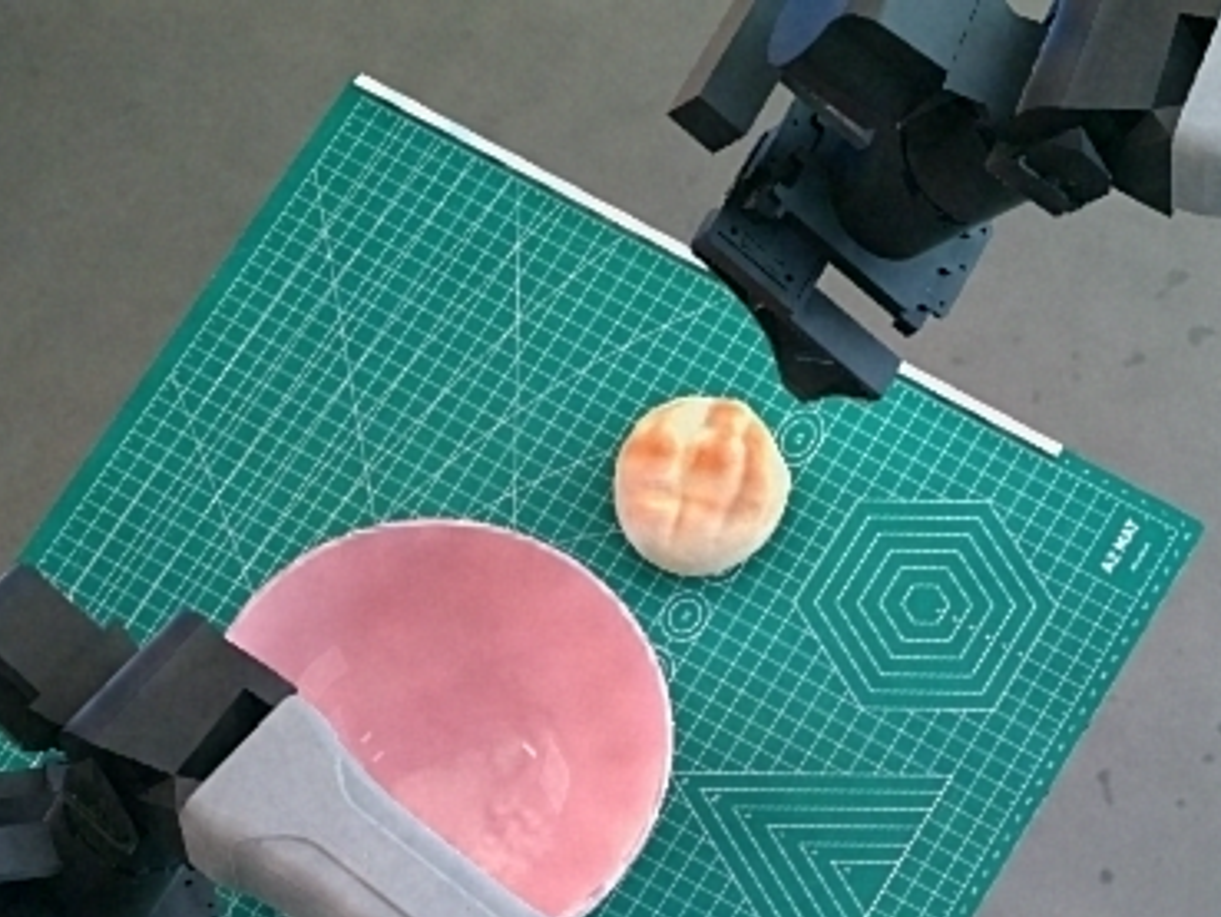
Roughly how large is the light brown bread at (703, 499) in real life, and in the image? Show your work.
Actual size ≈ 7.9 cm
Edges: (703, 397), (703, 575)
Size in pixels = 575 - 397 = 178 px
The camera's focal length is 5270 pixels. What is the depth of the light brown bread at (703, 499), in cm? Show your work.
Distance from the camera = focal length × actual size / size in pixels = 5270 × 7.9 / 178 = 233.9 cm
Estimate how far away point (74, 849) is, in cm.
205.8
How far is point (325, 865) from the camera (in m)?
1.92
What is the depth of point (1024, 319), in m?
3.24
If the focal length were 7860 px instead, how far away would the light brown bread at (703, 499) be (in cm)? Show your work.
Distance from the camera = focal length × actual size / size in pixels = 7860 × 7.9 / 178 = 348.8 cm
